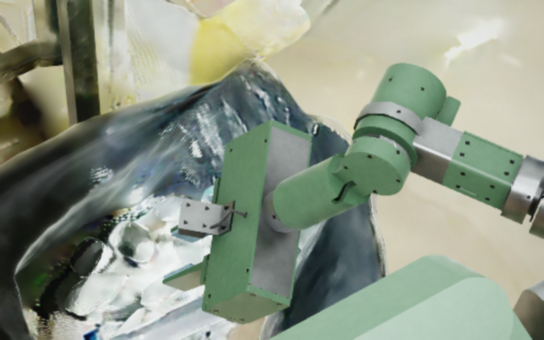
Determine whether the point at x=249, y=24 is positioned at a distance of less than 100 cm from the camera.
no

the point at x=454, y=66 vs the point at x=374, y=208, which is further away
the point at x=454, y=66

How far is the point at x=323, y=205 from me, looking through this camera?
173 cm

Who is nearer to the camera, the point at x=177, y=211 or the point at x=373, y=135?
the point at x=373, y=135

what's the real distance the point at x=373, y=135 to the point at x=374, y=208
24 cm

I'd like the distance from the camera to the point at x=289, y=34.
204 cm

